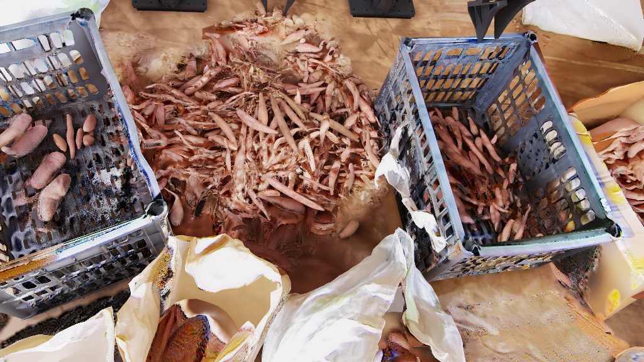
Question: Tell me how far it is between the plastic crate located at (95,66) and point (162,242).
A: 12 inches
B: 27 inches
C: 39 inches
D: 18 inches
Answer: D

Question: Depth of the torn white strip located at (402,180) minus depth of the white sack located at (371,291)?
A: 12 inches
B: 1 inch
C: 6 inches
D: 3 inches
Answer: C

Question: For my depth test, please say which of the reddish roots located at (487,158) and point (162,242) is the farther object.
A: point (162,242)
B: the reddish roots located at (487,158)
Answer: B

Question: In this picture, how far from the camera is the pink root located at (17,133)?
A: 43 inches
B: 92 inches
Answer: A

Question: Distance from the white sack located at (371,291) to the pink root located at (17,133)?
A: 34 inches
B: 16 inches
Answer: A

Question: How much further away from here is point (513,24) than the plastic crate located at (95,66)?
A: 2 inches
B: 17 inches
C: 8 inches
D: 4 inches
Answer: B

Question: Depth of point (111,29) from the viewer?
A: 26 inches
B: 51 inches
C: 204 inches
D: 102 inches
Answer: B

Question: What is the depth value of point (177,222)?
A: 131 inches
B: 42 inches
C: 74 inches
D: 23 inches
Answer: B

